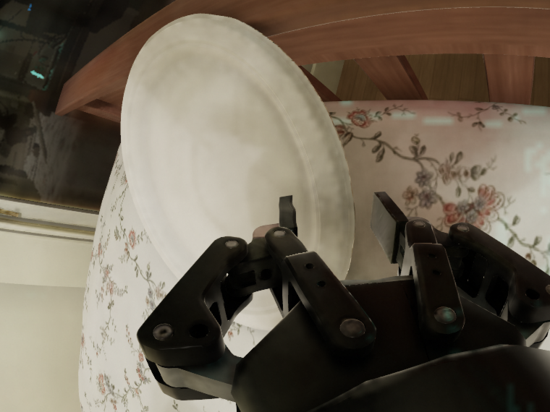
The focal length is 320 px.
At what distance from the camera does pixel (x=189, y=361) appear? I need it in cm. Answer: 7.5 cm
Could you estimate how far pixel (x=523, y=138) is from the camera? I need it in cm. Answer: 16.5 cm
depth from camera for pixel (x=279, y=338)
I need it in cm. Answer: 7.8 cm
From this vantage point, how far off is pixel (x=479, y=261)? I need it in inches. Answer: 4.4 in
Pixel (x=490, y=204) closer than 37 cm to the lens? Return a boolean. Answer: true
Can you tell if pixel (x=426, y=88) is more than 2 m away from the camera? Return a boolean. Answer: false
